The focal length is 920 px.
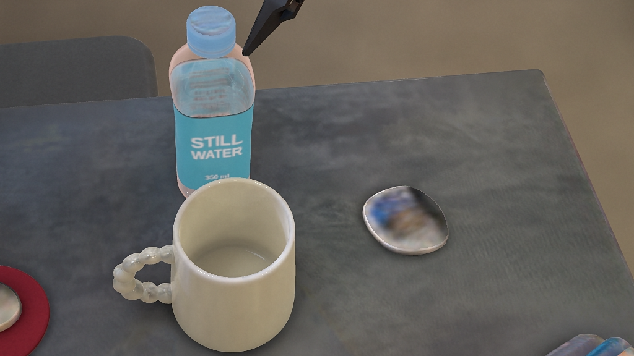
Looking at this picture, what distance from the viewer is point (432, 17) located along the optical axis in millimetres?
1974

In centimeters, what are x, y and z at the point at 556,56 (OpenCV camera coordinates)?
(50.0, -25.4, 193.2)

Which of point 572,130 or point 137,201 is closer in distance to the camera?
point 137,201

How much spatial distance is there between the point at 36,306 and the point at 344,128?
0.937 ft

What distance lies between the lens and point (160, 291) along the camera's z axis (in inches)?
25.17

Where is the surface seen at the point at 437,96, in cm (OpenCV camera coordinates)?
(10.5, -7.1, 80.4)

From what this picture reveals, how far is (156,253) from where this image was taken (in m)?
0.598

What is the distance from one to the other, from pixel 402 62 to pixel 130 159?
121.5cm

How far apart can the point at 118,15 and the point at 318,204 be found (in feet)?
4.247

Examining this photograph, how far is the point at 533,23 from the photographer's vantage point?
6.526 feet

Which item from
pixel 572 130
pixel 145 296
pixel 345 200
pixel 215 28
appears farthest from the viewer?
pixel 572 130

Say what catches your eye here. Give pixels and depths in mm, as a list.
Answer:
- cream mug (229, 291): 581 mm
- blurry multicoloured disc (410, 232): 707 mm

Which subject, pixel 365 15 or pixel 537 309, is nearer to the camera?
pixel 537 309

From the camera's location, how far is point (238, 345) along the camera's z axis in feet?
2.064

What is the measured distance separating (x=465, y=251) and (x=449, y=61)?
1235 mm

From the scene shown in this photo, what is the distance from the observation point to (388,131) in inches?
30.54

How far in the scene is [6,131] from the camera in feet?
2.435

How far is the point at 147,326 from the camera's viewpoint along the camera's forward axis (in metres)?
0.648
